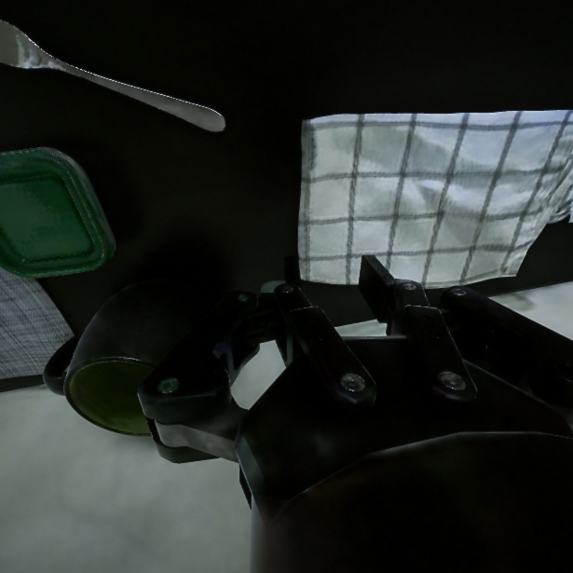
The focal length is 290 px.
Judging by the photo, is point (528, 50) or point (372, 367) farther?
point (528, 50)

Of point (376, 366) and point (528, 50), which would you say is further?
point (528, 50)

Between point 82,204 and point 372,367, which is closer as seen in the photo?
point 372,367

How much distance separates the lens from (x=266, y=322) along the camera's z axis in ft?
0.39

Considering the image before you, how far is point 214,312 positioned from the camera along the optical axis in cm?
10.7

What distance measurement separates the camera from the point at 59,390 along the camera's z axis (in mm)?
220

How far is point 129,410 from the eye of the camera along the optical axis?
242 millimetres

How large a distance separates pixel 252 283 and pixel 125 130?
0.519 ft

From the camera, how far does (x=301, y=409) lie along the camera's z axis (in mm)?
74

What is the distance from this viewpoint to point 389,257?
0.27 m

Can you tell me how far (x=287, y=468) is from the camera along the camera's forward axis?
0.06 meters

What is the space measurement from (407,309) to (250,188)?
0.17m

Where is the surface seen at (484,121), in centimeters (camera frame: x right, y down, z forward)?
(14.6, -12.1, 21.5)

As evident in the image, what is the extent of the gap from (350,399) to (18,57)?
0.28 m

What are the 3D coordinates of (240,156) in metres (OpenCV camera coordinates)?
(-0.035, -0.099, 0.223)

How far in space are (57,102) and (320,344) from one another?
0.25 metres

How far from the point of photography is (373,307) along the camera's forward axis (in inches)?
5.89

